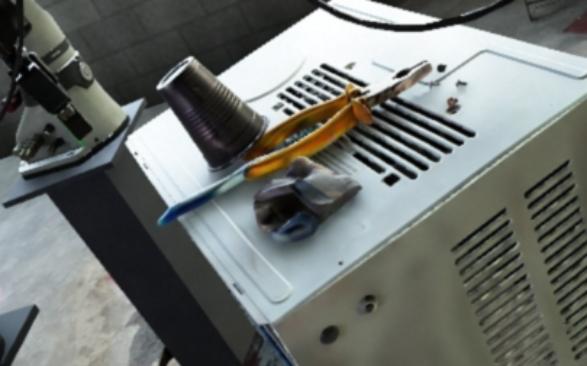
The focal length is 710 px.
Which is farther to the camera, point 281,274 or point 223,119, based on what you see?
point 223,119

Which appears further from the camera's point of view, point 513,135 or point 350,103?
point 350,103

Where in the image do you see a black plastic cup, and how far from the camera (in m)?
(235, 125), 0.671 m

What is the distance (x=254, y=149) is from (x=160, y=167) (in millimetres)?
142

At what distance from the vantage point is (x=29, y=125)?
1.225m

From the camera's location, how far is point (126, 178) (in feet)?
4.276

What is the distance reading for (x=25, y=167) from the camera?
4.189 ft

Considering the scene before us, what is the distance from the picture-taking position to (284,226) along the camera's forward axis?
1.862ft

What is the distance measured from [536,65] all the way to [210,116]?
29.2cm

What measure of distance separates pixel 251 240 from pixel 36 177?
802mm

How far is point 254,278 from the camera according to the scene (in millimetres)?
549

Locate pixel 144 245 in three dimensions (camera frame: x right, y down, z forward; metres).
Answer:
(-0.284, 0.118, 1.332)

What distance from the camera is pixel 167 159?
774 mm

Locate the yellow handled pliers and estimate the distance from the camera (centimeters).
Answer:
[345,112], 64.4 centimeters

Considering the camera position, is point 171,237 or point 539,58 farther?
point 171,237

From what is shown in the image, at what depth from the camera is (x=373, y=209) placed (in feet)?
1.813

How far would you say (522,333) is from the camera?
24.63 inches

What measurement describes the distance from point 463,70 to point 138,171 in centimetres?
83.5

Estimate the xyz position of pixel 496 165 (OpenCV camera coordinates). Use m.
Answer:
(0.152, -0.013, 0.538)
